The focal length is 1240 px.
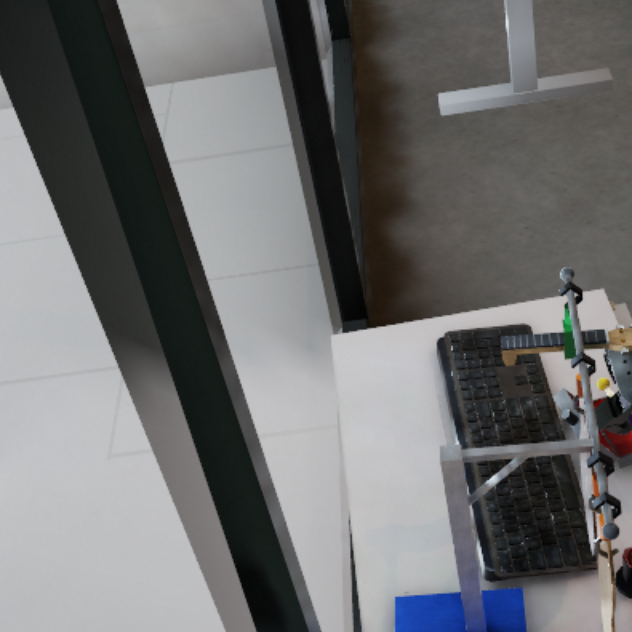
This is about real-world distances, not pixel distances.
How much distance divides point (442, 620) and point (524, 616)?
0.285 ft

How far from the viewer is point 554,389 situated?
1.60 m

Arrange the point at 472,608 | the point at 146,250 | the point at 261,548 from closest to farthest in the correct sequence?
the point at 146,250 → the point at 261,548 → the point at 472,608

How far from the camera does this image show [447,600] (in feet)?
4.41

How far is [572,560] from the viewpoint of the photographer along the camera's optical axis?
4.498 ft

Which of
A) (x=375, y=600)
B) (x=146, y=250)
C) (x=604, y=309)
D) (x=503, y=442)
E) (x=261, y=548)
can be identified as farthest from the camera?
(x=604, y=309)

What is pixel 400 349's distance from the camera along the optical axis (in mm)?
1713

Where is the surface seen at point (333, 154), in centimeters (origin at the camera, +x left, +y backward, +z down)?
(-3.5, -245.9, -32.0)

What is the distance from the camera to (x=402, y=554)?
1.44m

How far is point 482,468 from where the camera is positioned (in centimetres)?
149.0

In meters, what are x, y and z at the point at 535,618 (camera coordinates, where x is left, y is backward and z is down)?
(-0.237, -1.335, 0.327)

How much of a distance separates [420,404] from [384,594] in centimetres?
30.7

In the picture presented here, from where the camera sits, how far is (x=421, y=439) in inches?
61.93

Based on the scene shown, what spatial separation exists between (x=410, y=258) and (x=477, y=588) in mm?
1900

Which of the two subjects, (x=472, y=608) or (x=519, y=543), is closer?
(x=472, y=608)

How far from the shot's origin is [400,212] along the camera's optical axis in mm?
3262

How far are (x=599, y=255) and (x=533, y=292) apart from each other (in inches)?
7.99

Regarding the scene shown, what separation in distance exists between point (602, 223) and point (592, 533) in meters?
1.89

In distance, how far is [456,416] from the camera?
5.139 feet

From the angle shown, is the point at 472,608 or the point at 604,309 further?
the point at 604,309

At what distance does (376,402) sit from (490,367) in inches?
6.18

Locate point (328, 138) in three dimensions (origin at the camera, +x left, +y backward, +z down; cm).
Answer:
(-2.5, -243.6, -34.8)

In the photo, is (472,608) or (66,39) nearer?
(66,39)
